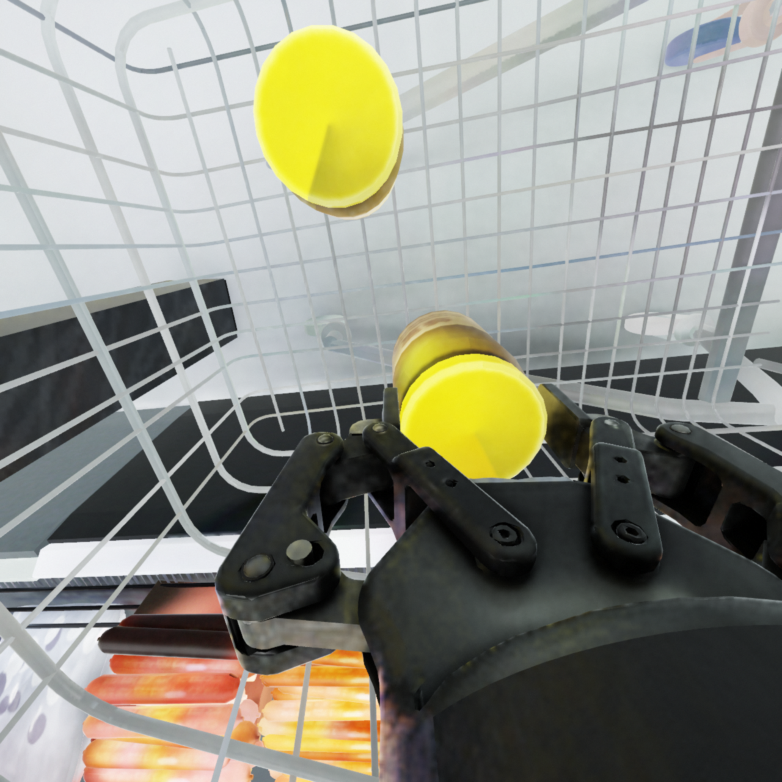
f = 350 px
* **planar fingertip move to the jar at (349, 121) (inches; use signs: + is right and up):** [-2, +5]
* **the metal shopping cart at (738, 328) distance (gripper tips) (inches):** 13
